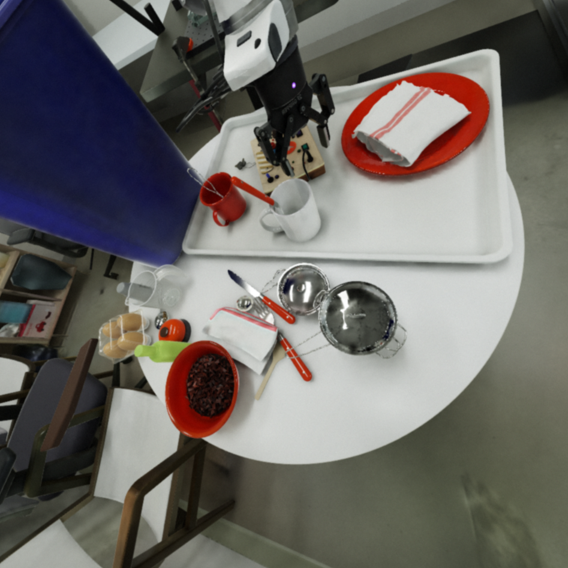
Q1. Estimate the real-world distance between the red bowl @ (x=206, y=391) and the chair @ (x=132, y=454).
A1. ~826 mm

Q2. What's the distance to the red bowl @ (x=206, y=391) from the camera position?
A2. ~386 mm

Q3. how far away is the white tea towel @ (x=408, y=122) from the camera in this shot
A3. ~388 mm

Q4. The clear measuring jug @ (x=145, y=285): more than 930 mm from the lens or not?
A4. nope

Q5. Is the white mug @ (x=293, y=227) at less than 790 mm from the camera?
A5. yep

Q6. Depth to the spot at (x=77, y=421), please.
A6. ~791 mm

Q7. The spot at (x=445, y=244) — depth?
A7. ~348 mm

